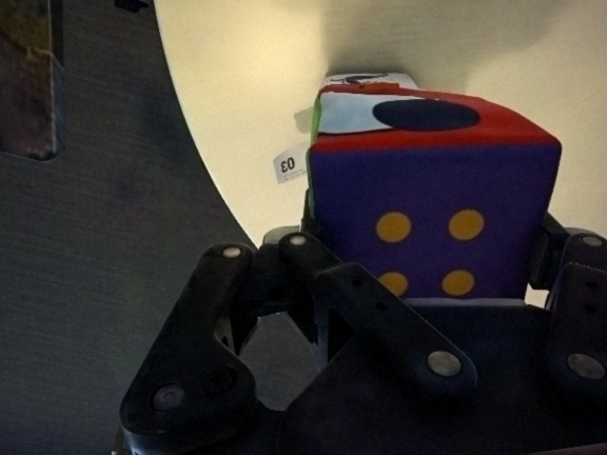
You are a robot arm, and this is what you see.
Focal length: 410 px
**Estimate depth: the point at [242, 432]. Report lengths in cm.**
Roughly 7.8 cm.

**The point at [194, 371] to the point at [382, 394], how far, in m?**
0.035 m

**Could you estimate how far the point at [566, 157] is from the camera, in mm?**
About 392 mm from the camera.

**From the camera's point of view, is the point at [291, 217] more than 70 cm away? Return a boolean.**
false

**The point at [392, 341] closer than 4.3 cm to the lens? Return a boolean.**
false

